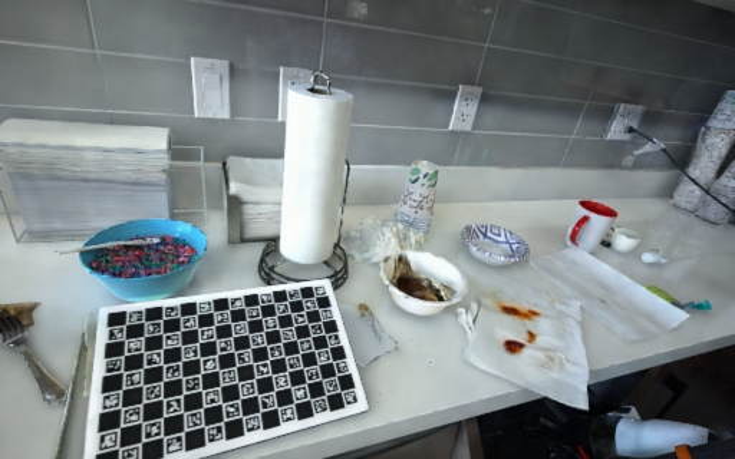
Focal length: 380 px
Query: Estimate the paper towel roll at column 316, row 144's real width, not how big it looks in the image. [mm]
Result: About 92 mm.
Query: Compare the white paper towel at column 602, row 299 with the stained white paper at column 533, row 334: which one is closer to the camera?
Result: The stained white paper.
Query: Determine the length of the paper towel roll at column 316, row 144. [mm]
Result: About 291 mm.
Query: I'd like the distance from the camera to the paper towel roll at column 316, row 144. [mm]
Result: About 561 mm.
